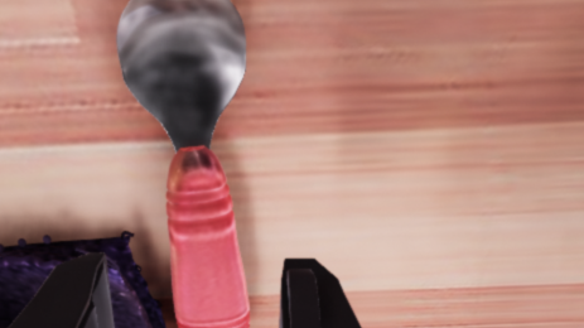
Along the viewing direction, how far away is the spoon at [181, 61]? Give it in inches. ~6.2 in.
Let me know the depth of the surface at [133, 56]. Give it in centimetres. ~15.3 cm.
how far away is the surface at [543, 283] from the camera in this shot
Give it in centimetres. ~21.0 cm.
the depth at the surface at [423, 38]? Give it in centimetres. ~16.1 cm.
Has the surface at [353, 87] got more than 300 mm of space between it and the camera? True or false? False.
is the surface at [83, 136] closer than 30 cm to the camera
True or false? True.
